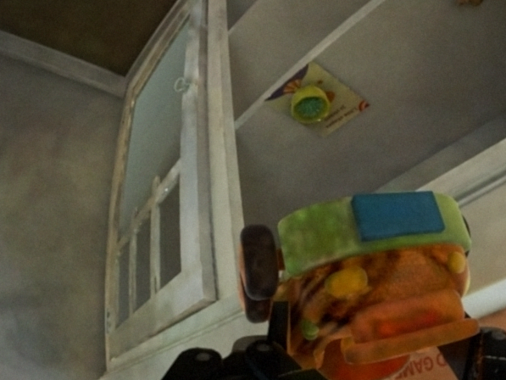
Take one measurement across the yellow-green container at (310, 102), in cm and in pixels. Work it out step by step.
Real size ~ 5.4 cm
Endpoints: (291, 108), (327, 98)
Size in the image = sqrt((327 - 291)**2 + (108 - 98)**2) = 37 px
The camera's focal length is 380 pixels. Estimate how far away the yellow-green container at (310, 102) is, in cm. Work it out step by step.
Distance from the camera = focal length * real size / size in the image = 380 * 5.4 / 37 = 55.5 cm
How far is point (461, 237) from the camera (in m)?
0.13
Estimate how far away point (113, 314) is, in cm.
78.5
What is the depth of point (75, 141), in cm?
96.8
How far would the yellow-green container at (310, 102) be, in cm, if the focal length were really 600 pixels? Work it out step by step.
Distance from the camera = focal length * real size / size in the image = 600 * 5.4 / 37 = 87.6 cm
